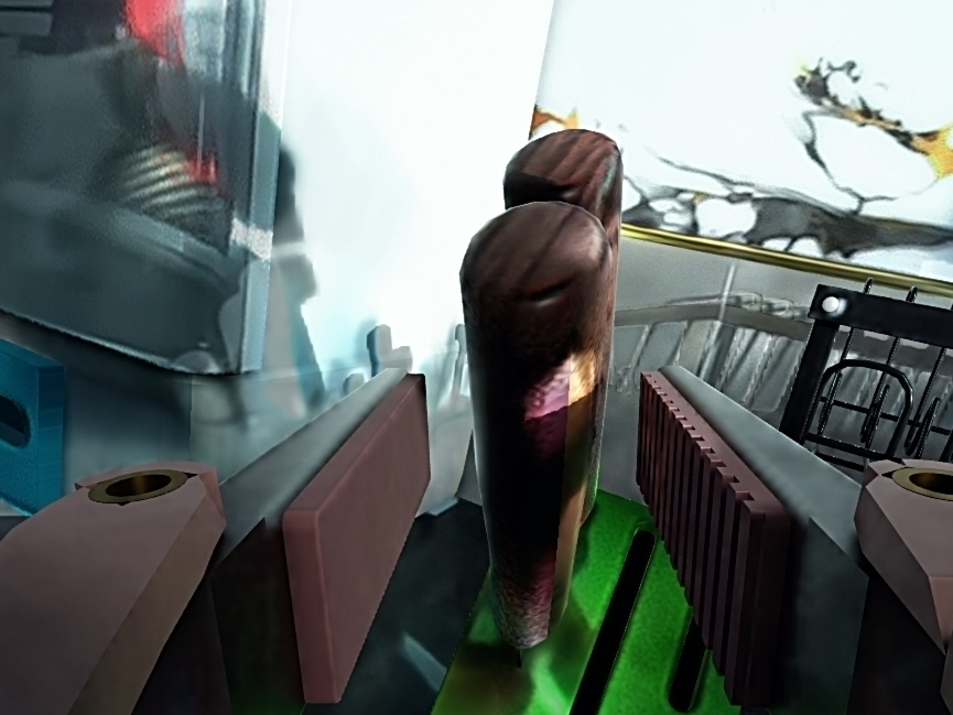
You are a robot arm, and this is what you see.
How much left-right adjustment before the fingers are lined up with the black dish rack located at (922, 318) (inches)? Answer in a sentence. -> The lateral move that lines the hand up with the black dish rack located at (922, 318) is 5.9 inches right.
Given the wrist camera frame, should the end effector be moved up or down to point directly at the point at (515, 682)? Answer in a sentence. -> To face the point at (515, 682) head-on, the arm should shift in its camera frame down.
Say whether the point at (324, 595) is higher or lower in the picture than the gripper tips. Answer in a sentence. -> In the picture, the point at (324, 595) appears lower than the gripper tips.
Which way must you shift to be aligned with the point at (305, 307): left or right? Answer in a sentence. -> The side of the gripper that the point at (305, 307) is on is the left.
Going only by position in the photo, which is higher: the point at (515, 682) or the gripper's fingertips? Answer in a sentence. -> In the photo, the gripper's fingertips appear higher than the point at (515, 682).
